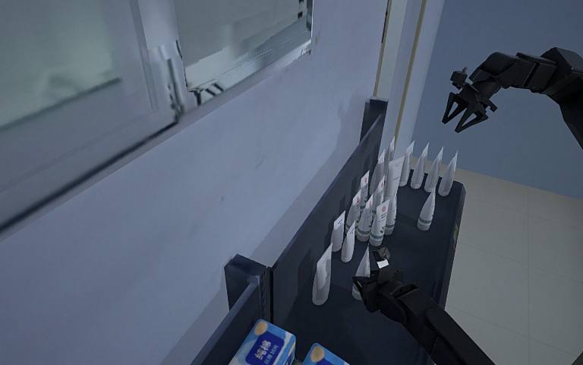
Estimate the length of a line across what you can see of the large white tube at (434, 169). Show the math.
Physical span ≈ 16.4 cm
Opposite edges: (428, 192), (440, 149)
Apparent span = sqrt((440 - 428)^2 + (192 - 149)^2) = 45 px
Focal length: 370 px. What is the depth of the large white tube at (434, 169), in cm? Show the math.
Distance = focal length * physical span / apparent span = 370 * 16.4 / 45 = 134.8 cm
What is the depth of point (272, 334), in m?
0.68
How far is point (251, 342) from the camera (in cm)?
66.5
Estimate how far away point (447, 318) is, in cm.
67.8
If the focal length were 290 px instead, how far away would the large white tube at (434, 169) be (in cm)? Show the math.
Distance = focal length * physical span / apparent span = 290 * 16.4 / 45 = 105.7 cm
